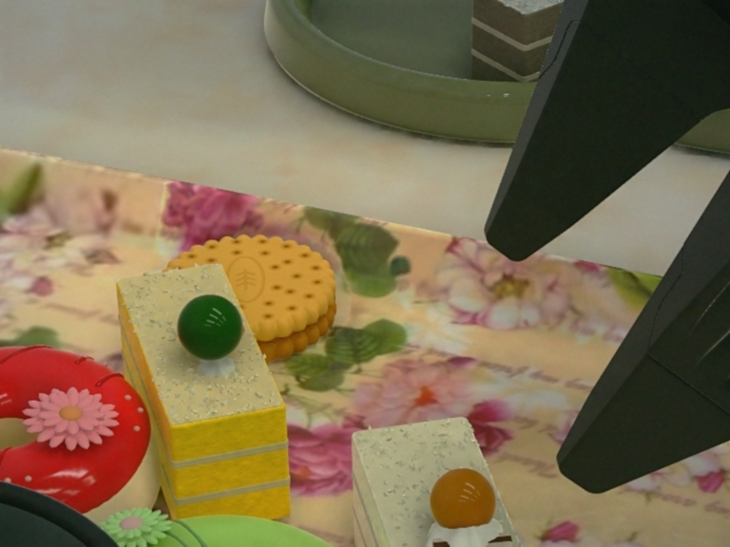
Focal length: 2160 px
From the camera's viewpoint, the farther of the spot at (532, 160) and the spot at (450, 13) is the spot at (450, 13).
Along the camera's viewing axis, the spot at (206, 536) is 451 mm out.
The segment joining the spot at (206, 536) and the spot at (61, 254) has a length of 172 mm.
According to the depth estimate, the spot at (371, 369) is 553 mm from the camera.
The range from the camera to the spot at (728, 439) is 395 mm.
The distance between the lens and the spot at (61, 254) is 603 mm.
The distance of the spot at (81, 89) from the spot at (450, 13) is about 126 mm.
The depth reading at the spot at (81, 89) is 694 mm.
